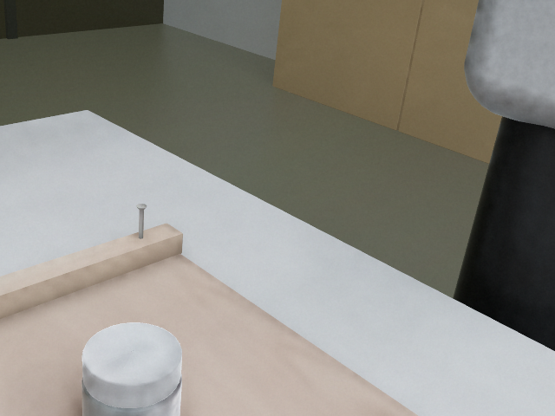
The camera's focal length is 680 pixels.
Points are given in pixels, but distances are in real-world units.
range the spot at <156, 403> to the spot at <517, 282> - 12.5 inches
the spot at <497, 56> distance from lens - 18.8 inches
measured depth of the spot at <238, 332> - 17.8 inches
